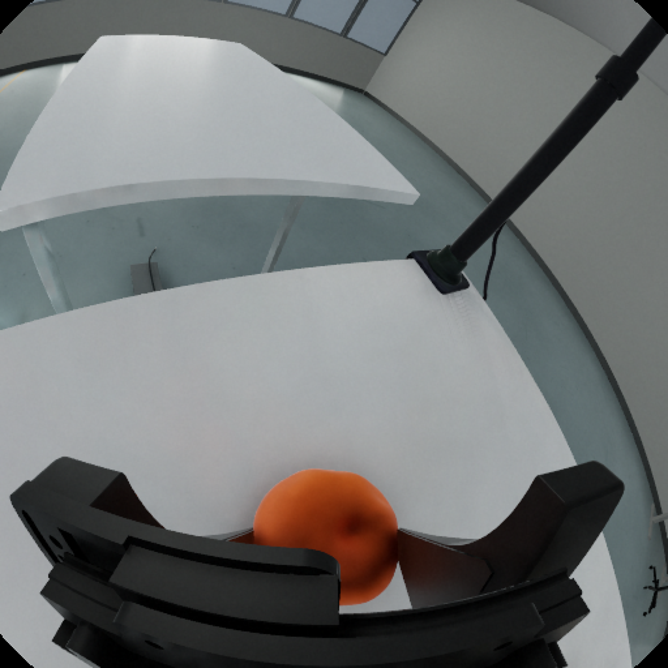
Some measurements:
- the 3d offset from hand to the side table @ [103, 148] in hand frame
I need it in inches.
= left: 10.2 / up: 11.1 / forward: 7.1
